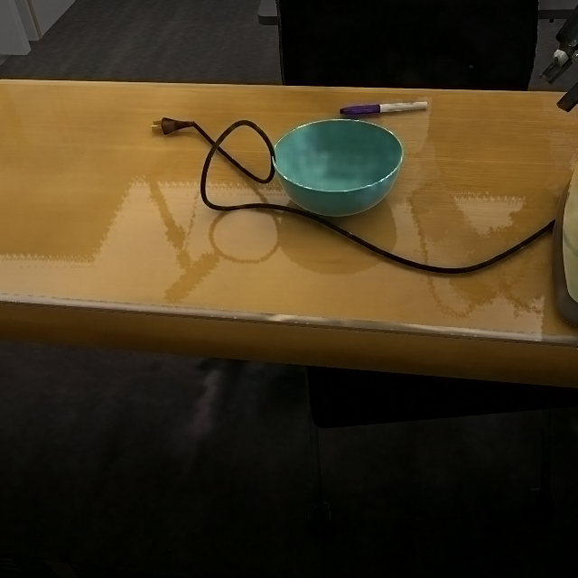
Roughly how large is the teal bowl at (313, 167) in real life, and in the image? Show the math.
Physical size ~ 16.8 cm
Edges: (274, 167), (400, 167)
Size in the image = 400 - 274 = 126 px
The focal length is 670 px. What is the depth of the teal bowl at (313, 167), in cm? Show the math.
Distance = focal length * physical size / size in the image = 670 * 16.8 / 126 = 89.3 cm
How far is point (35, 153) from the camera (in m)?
1.028
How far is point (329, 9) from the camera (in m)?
1.148
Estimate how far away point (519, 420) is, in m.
1.574
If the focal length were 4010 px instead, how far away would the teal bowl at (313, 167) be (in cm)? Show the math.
Distance = focal length * physical size / size in the image = 4010 * 16.8 / 126 = 534.7 cm
